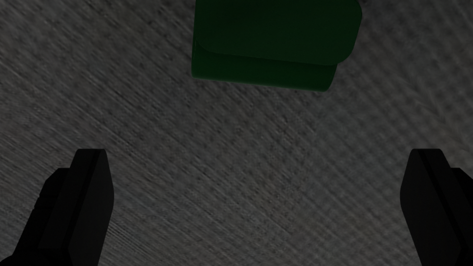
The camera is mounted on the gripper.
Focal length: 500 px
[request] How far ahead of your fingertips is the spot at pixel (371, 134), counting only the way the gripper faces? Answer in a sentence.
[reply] Looking down the gripper's axis, the fingertips are behind the spot at pixel (371, 134) by 149 millimetres.
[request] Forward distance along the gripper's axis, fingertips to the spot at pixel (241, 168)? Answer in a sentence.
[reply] The spot at pixel (241, 168) lies ahead of the gripper tips, along the gripper axis, by 151 millimetres.
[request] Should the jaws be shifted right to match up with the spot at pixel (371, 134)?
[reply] Yes.
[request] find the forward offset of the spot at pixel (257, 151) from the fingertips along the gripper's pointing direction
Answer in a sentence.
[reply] For the fingertips to be even with the spot at pixel (257, 151), the arm must advance 151 millimetres.
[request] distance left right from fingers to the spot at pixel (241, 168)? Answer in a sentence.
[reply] The horizontal offset in the image from the tool tip to the spot at pixel (241, 168) is 3 millimetres to the left.
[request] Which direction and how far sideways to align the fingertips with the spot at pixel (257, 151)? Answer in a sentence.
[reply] The side offset from the fingertips to the spot at pixel (257, 151) works out to 8 millimetres to the right.
